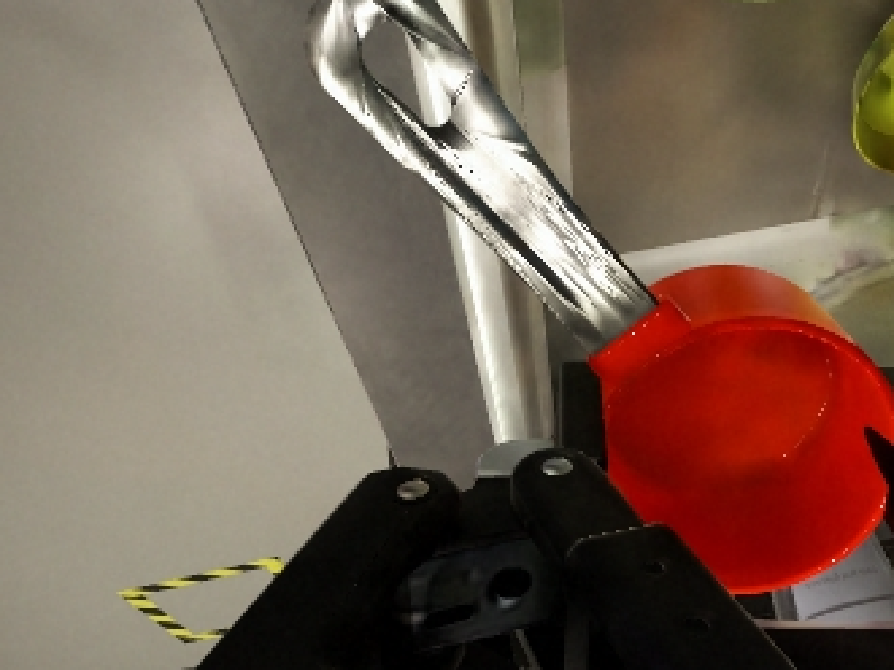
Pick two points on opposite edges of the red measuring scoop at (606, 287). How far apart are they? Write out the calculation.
Real span ≈ 12.6 cm
Endpoints: (319, 0), (861, 543)
Apparent span = √((861 − 319)² + (543 − 0)²) = 767 px
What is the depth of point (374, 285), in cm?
36.7
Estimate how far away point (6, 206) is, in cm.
137.1
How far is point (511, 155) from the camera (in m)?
0.13
